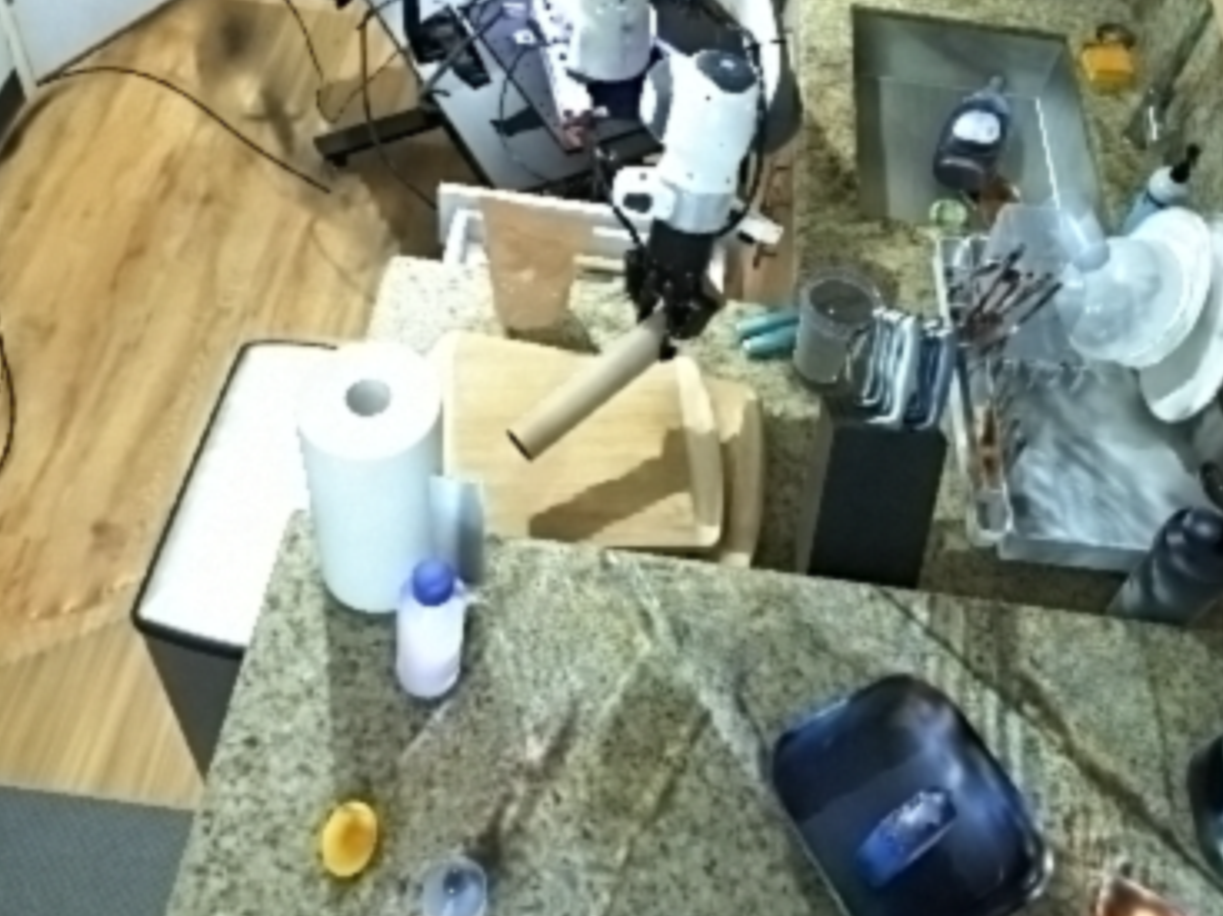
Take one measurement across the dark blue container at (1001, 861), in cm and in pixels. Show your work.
Real size: about 19.9 cm
Edge pixels: (819, 875), (996, 758)
Apparent size = sqrt((996 - 819)^2 + (875 - 758)^2) = 212 px
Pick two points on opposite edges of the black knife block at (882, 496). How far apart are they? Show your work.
Real size: about 14.6 cm
Edge pixels: (806, 482), (935, 507)
Apparent size = sqrt((935 - 806)^2 + (507 - 482)^2) = 131 px
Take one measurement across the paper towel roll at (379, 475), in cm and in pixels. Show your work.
Real size: about 12.4 cm
Edge pixels: (307, 489), (443, 464)
Apparent size = sqrt((443 - 307)^2 + (489 - 464)^2) = 138 px
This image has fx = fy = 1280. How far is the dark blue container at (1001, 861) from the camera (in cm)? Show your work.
Distance = focal length * real size / apparent size = 1280 * 19.9 / 212 = 120.2 cm
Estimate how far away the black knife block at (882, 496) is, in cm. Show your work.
Distance = focal length * real size / apparent size = 1280 * 14.6 / 131 = 142.7 cm
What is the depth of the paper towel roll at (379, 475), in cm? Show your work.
Distance = focal length * real size / apparent size = 1280 * 12.4 / 138 = 115.0 cm
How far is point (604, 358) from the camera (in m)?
1.469
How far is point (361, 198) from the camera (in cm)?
299.3
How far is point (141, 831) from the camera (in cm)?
205.1
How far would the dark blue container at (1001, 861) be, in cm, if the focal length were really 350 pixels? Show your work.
Distance = focal length * real size / apparent size = 350 * 19.9 / 212 = 32.9 cm
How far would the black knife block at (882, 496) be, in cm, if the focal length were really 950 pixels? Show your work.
Distance = focal length * real size / apparent size = 950 * 14.6 / 131 = 105.9 cm
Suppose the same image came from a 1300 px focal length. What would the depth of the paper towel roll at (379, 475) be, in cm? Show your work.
Distance = focal length * real size / apparent size = 1300 * 12.4 / 138 = 116.8 cm
